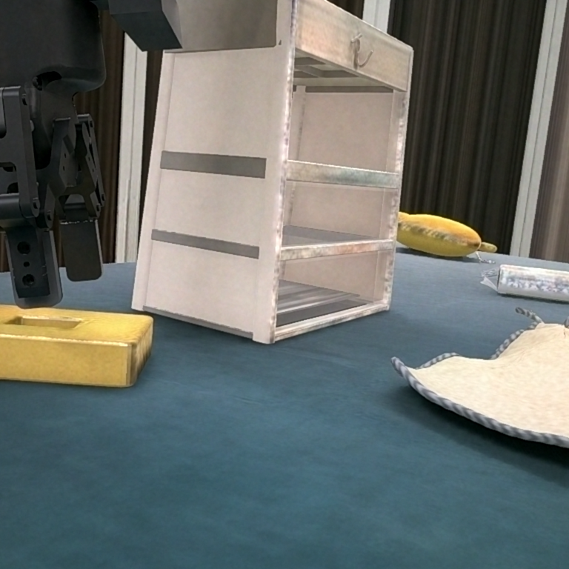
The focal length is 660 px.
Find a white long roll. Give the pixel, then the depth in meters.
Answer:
(521, 281), 0.785 meters

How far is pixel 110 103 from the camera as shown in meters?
1.365

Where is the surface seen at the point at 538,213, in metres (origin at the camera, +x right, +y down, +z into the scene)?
(0.729, -0.203, 1.876)

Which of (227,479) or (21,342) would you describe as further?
(21,342)

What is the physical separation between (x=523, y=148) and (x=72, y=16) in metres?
1.732

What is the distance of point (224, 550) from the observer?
211mm

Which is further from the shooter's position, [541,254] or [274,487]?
[541,254]

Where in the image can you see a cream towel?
(528,361)

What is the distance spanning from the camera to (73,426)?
298 mm

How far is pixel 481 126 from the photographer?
1778mm

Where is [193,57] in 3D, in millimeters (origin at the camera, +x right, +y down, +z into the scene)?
(-69, -172, 496)

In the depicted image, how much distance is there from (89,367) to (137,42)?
0.186 m

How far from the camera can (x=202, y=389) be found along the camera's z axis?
0.363 meters

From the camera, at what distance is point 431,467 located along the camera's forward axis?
28.8 cm

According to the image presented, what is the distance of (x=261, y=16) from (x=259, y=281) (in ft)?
0.597

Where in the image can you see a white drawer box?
(238, 211)

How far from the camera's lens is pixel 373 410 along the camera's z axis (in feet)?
1.159

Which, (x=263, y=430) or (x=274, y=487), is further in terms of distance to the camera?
(x=263, y=430)

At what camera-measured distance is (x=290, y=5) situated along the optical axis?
0.433 m

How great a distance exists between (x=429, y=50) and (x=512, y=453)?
1531 millimetres
